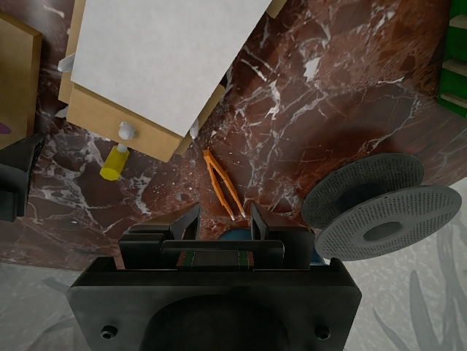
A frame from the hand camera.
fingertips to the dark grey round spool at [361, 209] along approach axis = 7.0 cm
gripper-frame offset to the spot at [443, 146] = 30.4 cm to the right, 1.9 cm up, 13.3 cm forward
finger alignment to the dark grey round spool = 16.7 cm to the right, 4.5 cm down
